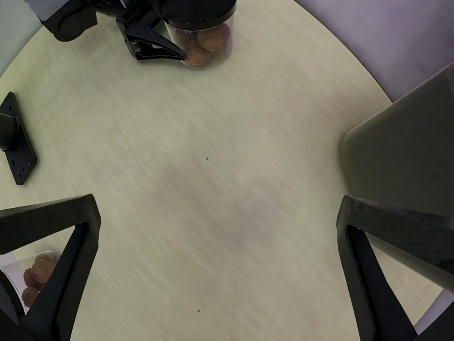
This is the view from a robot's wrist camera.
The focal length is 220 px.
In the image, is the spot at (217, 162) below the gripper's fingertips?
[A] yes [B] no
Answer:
B
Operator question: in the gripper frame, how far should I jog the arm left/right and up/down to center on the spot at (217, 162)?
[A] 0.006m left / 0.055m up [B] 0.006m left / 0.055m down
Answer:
B
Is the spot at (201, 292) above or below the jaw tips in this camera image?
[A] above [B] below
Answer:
B
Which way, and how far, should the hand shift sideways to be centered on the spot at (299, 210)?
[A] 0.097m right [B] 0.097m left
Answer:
A
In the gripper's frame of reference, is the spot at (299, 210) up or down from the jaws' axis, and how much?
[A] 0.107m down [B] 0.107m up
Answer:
A
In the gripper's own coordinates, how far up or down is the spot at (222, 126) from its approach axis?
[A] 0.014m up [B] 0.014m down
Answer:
B
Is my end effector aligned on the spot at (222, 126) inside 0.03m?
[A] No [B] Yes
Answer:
B
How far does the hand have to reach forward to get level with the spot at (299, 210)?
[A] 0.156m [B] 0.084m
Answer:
A
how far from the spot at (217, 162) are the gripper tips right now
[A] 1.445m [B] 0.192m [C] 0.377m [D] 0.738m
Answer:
B
